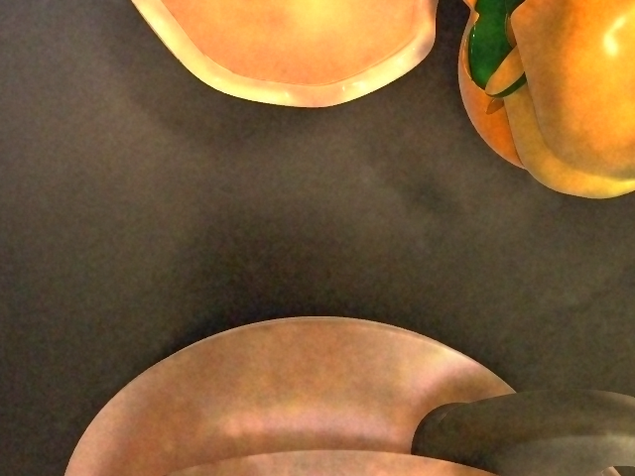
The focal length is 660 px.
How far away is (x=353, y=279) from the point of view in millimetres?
131

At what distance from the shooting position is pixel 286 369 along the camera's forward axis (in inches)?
4.22

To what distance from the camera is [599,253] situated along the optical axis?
13.0 cm

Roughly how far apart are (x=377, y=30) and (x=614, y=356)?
0.09 meters

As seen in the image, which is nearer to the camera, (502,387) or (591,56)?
(591,56)

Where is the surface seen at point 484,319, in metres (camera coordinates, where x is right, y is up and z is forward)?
(0.034, -0.017, 0.136)

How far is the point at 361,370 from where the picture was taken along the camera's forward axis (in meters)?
0.11

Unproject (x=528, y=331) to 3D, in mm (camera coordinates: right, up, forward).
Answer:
(44, -19, 138)

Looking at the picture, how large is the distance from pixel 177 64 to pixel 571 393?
80 mm

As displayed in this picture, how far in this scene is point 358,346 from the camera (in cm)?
11.3

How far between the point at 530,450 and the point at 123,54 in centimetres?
8.7

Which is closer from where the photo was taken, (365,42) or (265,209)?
(365,42)

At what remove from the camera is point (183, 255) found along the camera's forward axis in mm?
128

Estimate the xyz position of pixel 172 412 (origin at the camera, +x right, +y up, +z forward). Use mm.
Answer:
(-23, -28, 106)

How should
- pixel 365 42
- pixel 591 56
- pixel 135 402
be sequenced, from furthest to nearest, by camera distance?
pixel 135 402
pixel 365 42
pixel 591 56

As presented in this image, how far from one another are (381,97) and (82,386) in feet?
0.28

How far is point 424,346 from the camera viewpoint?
118 mm

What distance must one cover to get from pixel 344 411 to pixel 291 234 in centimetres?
3.9

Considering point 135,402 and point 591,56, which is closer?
point 591,56

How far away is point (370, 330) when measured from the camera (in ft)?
0.38

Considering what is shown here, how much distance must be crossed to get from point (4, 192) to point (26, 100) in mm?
18

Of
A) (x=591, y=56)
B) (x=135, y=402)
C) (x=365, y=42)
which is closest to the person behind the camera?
(x=591, y=56)

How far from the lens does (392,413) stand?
100 mm
